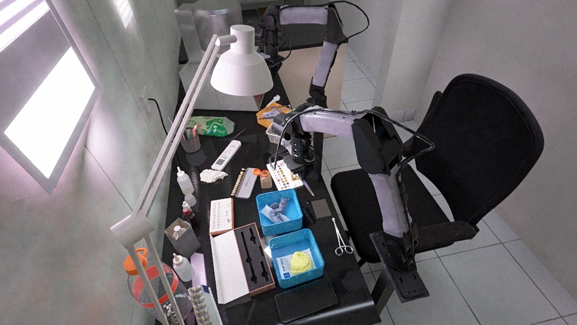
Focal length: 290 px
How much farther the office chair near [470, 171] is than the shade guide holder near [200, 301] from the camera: 409 millimeters.
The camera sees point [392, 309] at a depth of 1453 millimeters.
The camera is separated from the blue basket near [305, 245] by 890 millimeters.
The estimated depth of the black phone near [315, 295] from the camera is 777 millimeters.
